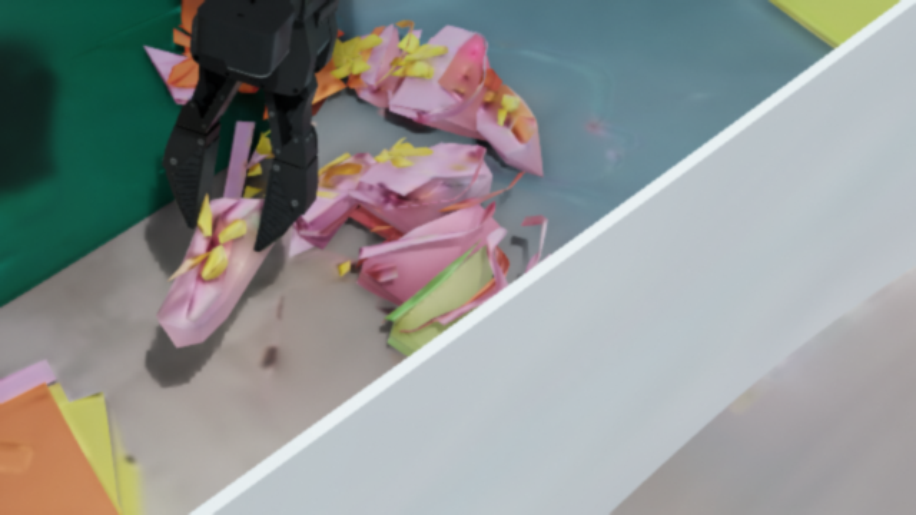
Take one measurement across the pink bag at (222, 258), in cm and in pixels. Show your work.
Physical size: about 11.6 cm
Edges: (184, 345), (249, 199)
Apparent size = sqrt((249 - 184)^2 + (345 - 199)^2) = 160 px
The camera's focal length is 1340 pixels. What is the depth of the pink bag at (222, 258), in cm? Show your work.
Depth = focal length * physical size / apparent size = 1340 * 11.6 / 160 = 97.2 cm
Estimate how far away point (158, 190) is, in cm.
114.7
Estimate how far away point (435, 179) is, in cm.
112.1
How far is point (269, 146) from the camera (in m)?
1.181
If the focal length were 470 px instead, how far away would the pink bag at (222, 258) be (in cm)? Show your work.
Depth = focal length * physical size / apparent size = 470 * 11.6 / 160 = 34.1 cm
